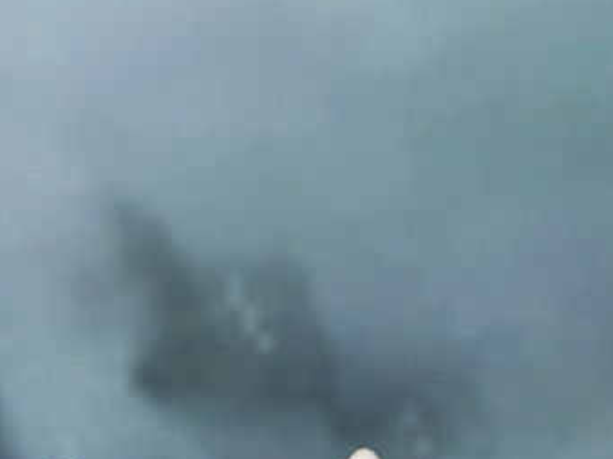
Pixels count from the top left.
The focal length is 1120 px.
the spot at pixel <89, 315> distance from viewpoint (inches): 6.0
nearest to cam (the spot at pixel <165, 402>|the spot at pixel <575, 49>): spot at pixel <575, 49>
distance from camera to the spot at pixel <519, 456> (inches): 6.8
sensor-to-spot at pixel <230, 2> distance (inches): 5.2
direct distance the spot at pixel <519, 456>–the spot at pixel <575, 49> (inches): 2.6
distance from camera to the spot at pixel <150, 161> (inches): 5.6
